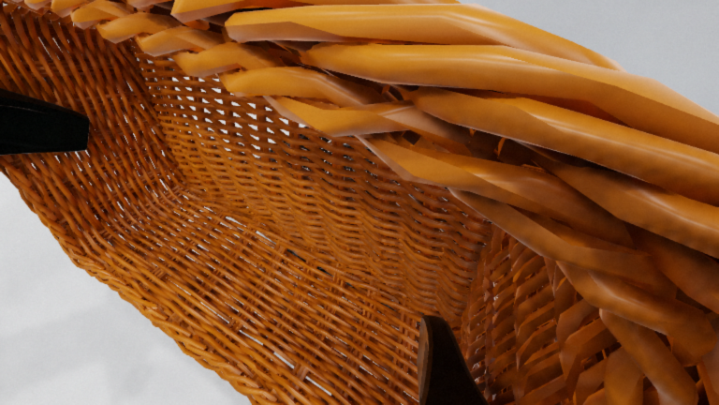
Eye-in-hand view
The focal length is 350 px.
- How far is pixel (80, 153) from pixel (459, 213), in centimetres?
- 23.5 cm
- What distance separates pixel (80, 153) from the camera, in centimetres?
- 22.2 cm
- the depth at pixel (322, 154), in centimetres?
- 16.3 cm
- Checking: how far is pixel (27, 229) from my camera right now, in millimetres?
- 440 mm
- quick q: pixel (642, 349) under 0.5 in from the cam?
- No
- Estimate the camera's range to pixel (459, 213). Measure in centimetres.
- 13.6 cm
